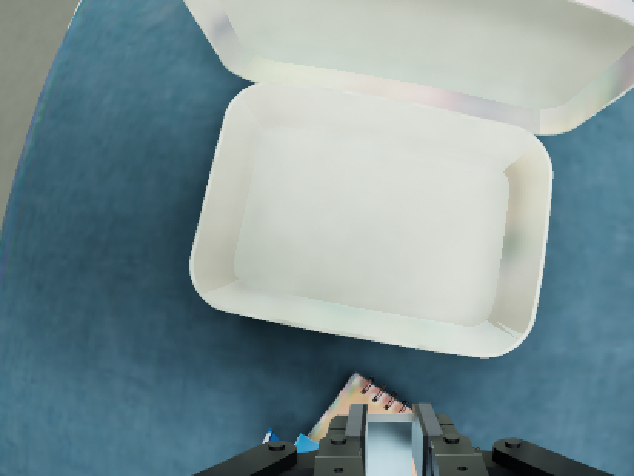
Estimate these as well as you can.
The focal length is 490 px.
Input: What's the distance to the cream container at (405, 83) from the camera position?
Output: around 10.0in
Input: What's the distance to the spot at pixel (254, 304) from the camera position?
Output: around 10.1in
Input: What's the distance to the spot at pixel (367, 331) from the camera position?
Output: around 9.6in
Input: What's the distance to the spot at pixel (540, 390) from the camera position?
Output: around 10.2in
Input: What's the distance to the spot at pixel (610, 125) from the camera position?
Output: around 11.0in
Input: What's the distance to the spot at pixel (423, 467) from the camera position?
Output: around 5.6in
